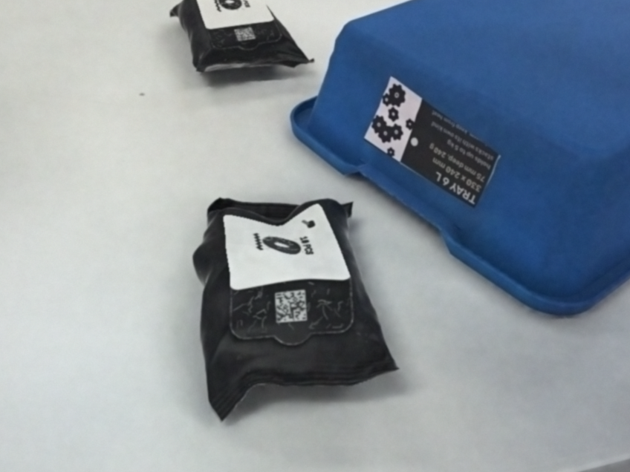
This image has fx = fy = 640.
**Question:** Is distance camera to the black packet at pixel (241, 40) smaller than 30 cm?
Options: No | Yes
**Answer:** No

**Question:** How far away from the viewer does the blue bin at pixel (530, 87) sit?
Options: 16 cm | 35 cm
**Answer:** 35 cm

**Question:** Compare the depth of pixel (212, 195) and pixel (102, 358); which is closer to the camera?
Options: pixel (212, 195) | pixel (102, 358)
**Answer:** pixel (102, 358)

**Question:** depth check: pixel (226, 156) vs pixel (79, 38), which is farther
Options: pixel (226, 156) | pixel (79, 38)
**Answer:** pixel (79, 38)

